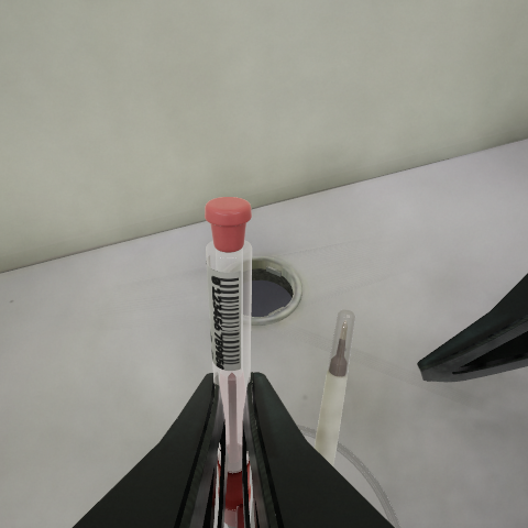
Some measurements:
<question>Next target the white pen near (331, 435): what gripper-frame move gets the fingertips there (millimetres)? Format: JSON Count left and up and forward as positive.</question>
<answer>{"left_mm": -32, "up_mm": -26, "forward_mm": 7}</answer>
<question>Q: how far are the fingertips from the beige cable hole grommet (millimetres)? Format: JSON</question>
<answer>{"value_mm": 200}</answer>
